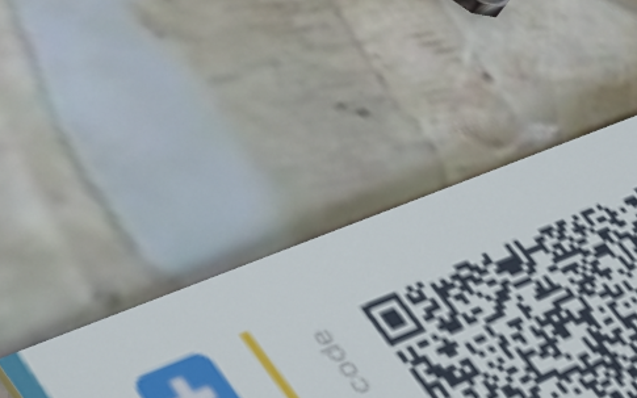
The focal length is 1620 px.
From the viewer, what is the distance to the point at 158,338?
0.285 metres

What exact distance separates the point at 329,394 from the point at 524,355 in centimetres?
4.8

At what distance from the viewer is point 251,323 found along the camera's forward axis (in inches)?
11.63

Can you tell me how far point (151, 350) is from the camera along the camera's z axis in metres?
0.282

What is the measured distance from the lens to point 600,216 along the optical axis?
14.03 inches

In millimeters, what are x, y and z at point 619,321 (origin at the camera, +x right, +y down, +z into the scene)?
(63, 26, 338)

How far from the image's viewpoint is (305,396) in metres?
0.290

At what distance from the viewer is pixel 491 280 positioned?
0.329 metres

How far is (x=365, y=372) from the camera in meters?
0.300

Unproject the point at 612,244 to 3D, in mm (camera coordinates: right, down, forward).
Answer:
(64, 10, 352)

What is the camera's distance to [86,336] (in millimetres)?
278

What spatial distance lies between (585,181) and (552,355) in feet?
0.176

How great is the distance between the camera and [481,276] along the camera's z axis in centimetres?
32.9

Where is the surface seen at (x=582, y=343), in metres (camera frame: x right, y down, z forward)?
(0.054, 0.029, 0.329)
